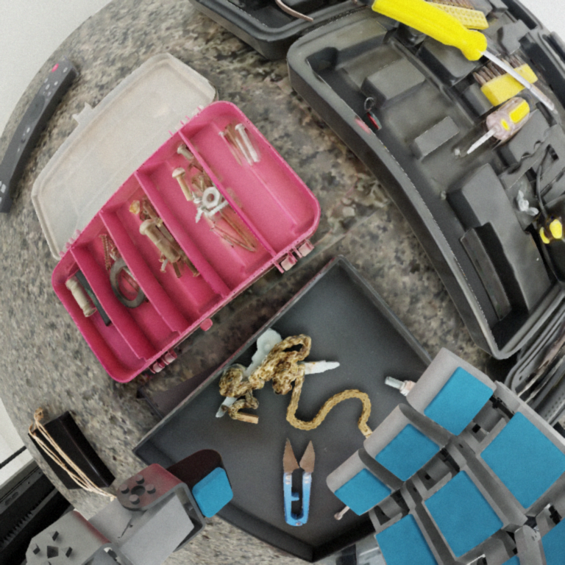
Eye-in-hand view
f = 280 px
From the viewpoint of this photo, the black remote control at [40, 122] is 6 inches away.
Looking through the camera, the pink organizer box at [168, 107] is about 7 inches away.
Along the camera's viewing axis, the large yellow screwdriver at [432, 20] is 4 inches out.
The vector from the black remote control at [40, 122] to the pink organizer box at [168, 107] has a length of 6 inches.
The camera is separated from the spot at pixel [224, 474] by 4 inches.
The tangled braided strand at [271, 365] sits 7 inches from the camera.
